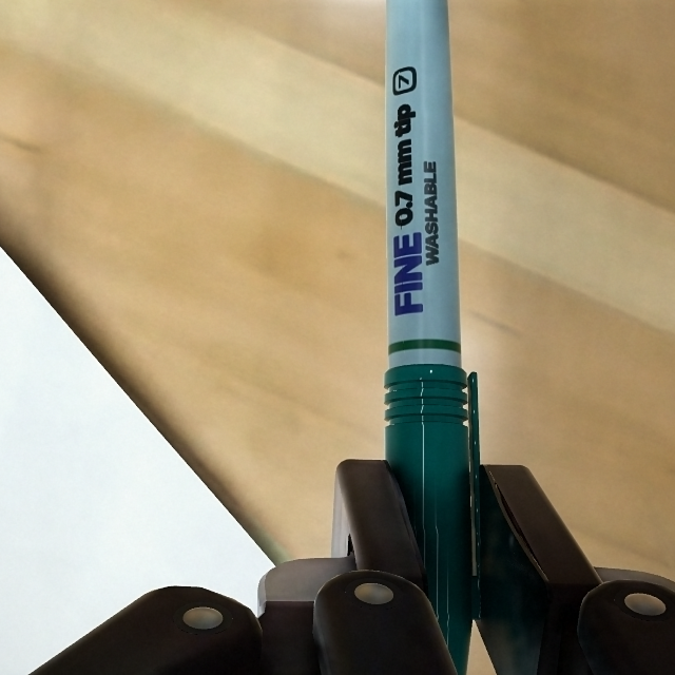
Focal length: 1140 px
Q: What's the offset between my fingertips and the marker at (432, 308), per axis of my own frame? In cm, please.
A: 0.0 right, 2.9 up, 0.9 forward
